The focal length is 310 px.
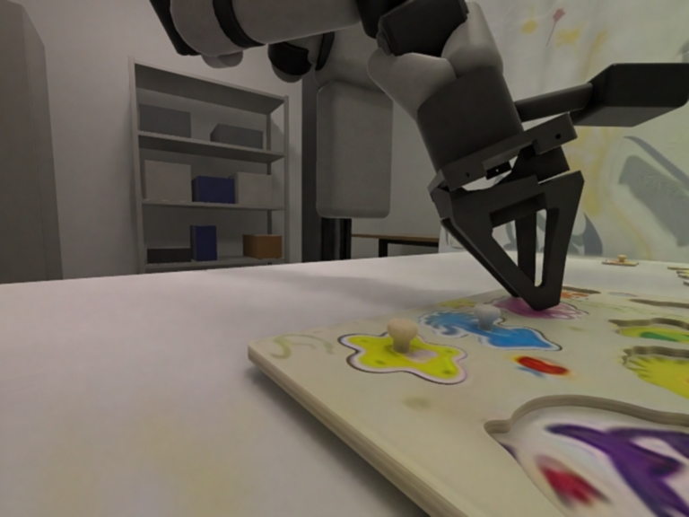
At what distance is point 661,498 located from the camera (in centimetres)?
6.0

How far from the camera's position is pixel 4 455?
0.077 m

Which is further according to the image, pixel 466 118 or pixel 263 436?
pixel 466 118

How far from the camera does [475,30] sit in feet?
0.631

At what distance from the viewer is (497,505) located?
5.3 centimetres

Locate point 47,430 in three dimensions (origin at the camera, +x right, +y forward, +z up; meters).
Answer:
(-0.082, 0.087, -0.048)

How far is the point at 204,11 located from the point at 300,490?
394 mm

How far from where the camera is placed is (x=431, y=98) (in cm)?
18.8

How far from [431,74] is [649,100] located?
117mm

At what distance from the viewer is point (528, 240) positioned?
0.732 feet

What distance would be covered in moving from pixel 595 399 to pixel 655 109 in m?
0.179

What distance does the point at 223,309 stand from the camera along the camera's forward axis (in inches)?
8.39

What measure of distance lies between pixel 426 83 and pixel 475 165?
0.068 metres

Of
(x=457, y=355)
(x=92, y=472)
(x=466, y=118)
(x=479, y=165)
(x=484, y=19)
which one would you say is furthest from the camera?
(x=484, y=19)

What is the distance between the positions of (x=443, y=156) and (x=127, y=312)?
8.85 inches

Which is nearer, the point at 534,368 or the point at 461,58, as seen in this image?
the point at 534,368

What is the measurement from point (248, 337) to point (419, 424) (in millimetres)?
108

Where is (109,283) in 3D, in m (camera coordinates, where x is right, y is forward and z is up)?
(-0.226, 0.300, -0.024)

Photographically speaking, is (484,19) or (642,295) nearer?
(484,19)

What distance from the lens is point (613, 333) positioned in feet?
0.498

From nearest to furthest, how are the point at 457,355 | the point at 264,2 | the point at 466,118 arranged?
the point at 457,355 < the point at 466,118 < the point at 264,2

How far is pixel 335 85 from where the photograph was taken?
640 millimetres

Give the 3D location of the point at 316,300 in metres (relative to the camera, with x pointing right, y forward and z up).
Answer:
(-0.022, 0.242, -0.032)
